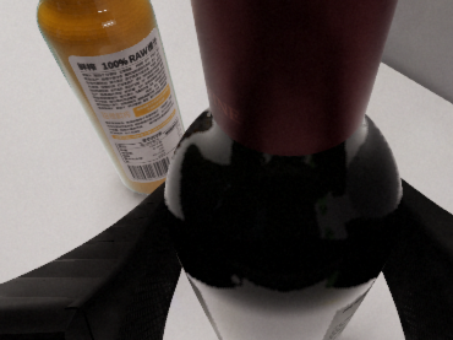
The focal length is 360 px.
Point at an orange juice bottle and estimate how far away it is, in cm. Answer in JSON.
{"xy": [129, 90], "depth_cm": 18.4}
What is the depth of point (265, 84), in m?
0.048
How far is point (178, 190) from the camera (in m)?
0.076
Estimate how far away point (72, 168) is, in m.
0.272
